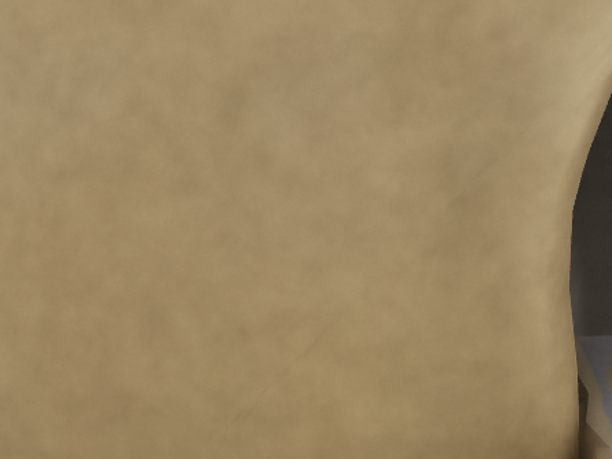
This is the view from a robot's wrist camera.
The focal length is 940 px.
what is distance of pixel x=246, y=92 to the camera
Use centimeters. 6.8
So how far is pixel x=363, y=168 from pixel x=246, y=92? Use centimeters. 1.0
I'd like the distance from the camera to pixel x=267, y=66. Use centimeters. 6.8
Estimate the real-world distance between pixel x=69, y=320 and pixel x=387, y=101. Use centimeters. 2.8
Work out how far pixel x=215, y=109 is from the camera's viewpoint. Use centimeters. 6.8
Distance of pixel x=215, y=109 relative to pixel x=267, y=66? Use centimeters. 0.5
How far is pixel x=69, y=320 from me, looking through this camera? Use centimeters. 6.8
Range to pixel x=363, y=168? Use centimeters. 6.9
